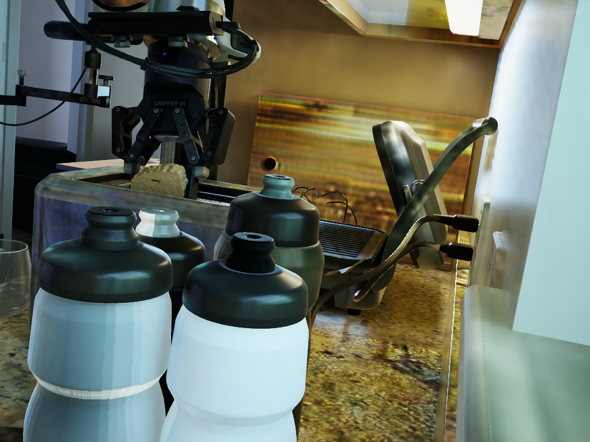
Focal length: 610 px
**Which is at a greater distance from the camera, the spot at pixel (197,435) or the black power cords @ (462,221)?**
It would be the black power cords @ (462,221).

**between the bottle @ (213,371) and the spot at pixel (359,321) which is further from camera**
I'd go with the spot at pixel (359,321).

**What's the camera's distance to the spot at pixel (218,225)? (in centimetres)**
Approximately 60.3 centimeters.

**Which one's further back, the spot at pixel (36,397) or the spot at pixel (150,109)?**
The spot at pixel (150,109) is the more distant one.

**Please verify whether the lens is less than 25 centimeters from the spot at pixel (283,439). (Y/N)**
N

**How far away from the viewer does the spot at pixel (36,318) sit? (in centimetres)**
That's 31.2 centimeters.

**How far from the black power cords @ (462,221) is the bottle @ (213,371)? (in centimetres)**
approx 51.0 centimeters

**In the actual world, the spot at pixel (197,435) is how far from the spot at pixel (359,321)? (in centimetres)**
About 62.9 centimeters, straight-line.

